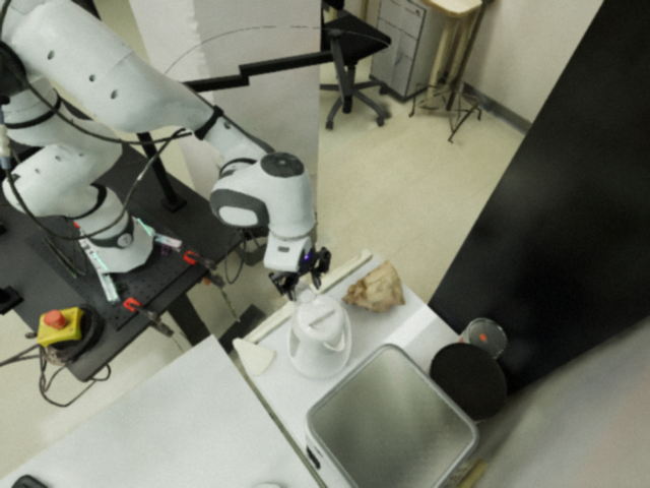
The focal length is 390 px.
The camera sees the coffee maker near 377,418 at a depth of 0.584 meters.
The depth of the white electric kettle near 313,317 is 0.822 meters.
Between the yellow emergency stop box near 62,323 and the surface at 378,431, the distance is 0.827 meters.
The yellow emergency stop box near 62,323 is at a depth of 0.963 meters.
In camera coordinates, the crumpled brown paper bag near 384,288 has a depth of 1.040 meters.
